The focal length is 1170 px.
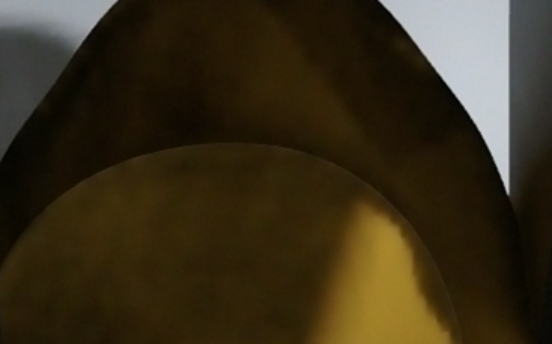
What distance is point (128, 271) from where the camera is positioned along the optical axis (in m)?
0.093

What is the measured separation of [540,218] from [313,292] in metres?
0.049

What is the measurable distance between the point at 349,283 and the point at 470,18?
17.6cm

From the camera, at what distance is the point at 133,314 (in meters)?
0.090

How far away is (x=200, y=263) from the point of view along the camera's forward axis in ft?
0.301

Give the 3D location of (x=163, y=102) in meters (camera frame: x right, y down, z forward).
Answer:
(-0.013, -0.008, 0.138)

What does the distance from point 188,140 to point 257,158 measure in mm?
35

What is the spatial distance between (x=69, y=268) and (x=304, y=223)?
0.063 feet

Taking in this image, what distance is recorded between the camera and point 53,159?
141 mm

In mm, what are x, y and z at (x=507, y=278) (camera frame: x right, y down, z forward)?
(27, 13, 138)

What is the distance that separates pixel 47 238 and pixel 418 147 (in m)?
0.054

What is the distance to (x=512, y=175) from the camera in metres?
0.151

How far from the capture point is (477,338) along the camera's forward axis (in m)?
0.132

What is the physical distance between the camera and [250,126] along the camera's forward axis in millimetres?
136

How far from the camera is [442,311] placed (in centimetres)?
10.3

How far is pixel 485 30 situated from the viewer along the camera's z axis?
0.260 m

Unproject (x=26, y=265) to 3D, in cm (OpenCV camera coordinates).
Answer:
(-2.1, 0.8, 10.0)
